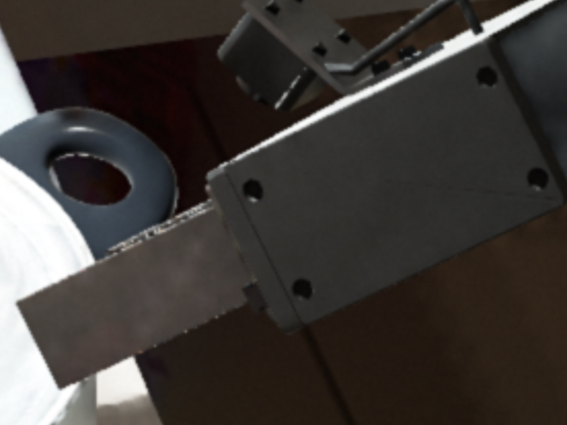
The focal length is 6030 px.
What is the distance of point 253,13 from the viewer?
1510 mm

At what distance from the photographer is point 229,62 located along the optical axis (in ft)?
4.981

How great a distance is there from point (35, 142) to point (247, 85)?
1.366 ft

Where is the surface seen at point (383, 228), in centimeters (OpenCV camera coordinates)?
(2.4, 0.4, 143.8)

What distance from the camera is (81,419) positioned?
5.990 feet

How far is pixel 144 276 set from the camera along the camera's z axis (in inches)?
59.76

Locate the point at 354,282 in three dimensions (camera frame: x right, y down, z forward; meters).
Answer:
(0.017, 0.017, 1.444)

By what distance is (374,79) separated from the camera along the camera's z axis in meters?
1.502

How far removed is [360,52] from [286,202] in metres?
0.091

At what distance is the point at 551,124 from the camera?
1429mm

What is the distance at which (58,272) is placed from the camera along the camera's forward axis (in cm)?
185.6

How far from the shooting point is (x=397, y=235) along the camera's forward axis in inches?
56.58

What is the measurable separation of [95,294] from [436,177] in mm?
130

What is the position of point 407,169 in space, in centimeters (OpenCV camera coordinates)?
(2.9, -1.0, 143.2)

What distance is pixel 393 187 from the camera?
1.435 metres
